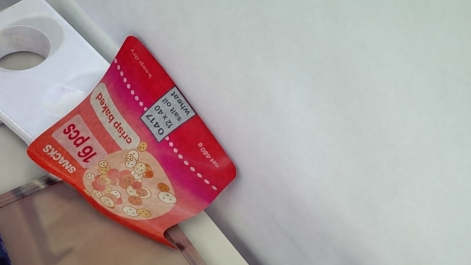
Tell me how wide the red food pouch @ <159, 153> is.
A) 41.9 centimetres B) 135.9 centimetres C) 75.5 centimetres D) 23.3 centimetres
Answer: D
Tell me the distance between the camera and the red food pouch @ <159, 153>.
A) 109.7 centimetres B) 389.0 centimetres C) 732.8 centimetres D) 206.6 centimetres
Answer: A
